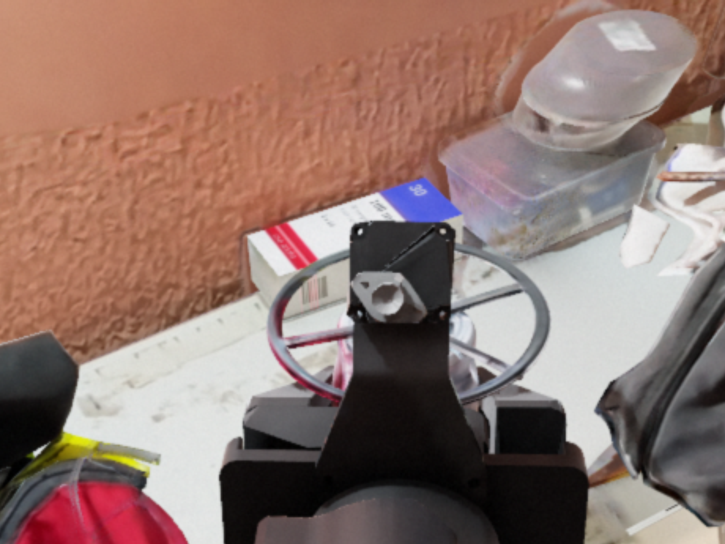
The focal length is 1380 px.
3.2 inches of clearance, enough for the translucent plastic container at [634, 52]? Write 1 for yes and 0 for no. 1
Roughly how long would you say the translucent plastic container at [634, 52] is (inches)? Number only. 3.6
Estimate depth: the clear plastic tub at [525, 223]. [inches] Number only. 29.7
